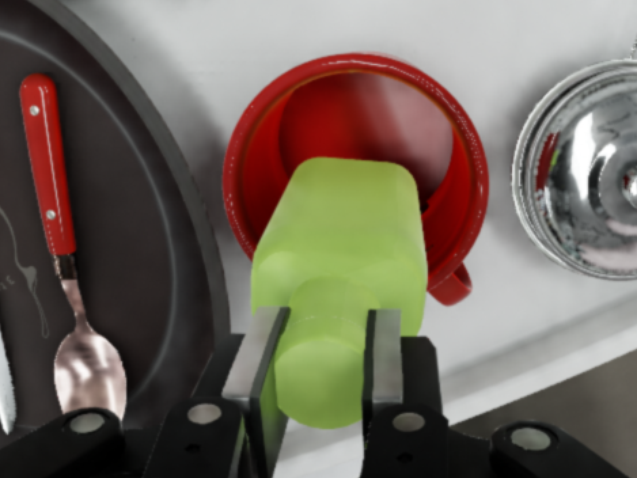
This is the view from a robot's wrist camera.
Question: What distance is the green bottle near column 366, row 216 from the camera at? Tell me briefly.
Answer: Maybe 0.177 m.

Question: The surface at column 497, row 99 or the surface at column 321, row 336, which one's closer? Tell me briefly.
Answer: Pretty sure it's the surface at column 321, row 336.

Question: Does the gap between the lens and the surface at column 151, row 442 exceed 0.3 m?
Answer: No

Question: does the surface at column 611, row 408 exceed 2 m in distance from the camera
Answer: No

Question: I want to know how far the surface at column 257, row 7 is from the camera. Tell me briefly.
Answer: About 0.292 m from the camera.

